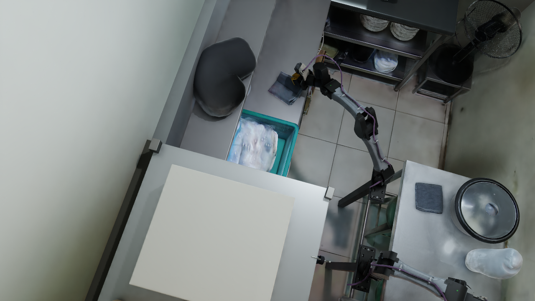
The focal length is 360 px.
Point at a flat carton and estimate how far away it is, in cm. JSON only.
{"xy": [198, 251], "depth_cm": 93.0}
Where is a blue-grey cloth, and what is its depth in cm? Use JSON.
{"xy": [426, 195], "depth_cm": 185.9}
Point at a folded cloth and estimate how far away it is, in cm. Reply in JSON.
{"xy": [281, 90], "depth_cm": 192.7}
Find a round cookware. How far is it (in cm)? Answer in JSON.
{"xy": [484, 216], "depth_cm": 170.6}
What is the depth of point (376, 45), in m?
2.457
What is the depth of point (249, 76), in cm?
157.7
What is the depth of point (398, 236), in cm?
179.7
